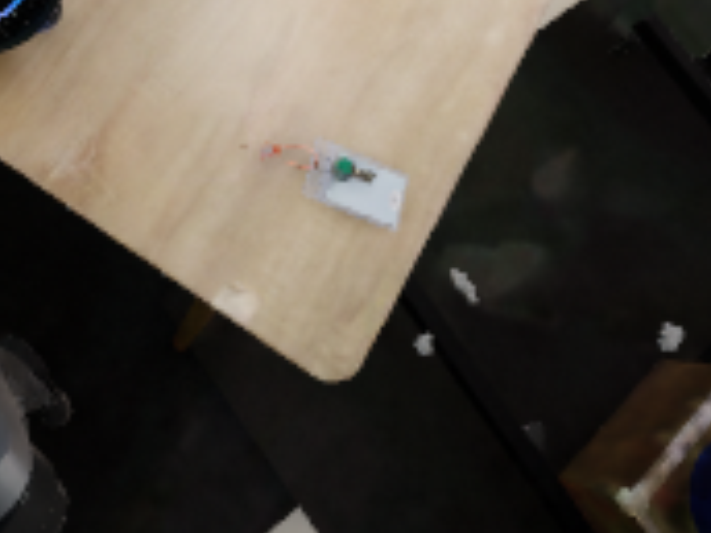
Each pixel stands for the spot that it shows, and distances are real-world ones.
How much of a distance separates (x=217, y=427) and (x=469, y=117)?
895 millimetres

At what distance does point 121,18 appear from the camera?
1.945 feet

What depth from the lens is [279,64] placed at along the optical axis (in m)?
0.67

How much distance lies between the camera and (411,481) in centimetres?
155.8

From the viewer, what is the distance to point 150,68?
0.60 meters

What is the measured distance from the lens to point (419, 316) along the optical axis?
1447 millimetres

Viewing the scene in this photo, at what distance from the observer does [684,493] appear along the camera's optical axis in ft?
4.73

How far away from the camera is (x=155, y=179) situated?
605 mm

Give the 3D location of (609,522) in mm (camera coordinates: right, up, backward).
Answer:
(406, -432, -1498)

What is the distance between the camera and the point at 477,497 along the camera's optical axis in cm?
162.2

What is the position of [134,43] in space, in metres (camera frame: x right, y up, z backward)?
(-0.234, 0.239, -0.598)

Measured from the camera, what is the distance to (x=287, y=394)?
4.738 ft

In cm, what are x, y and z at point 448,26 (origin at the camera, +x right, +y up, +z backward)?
(9.5, 29.1, -76.3)
